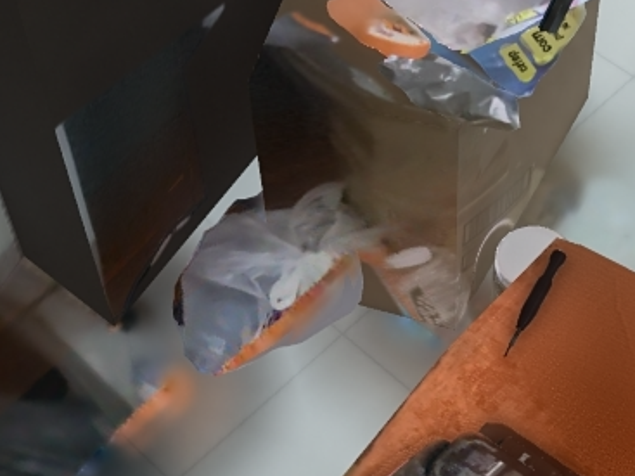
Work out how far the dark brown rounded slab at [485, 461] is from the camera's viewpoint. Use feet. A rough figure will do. 4 ft
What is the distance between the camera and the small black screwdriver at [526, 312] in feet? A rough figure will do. 5 ft
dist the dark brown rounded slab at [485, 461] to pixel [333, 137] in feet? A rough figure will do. 2 ft
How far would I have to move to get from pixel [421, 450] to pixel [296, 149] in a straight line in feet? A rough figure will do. 2 ft
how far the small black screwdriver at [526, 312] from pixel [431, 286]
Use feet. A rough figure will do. 2 ft
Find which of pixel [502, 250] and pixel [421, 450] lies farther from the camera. Pixel [502, 250]
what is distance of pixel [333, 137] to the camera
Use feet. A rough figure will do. 6 ft
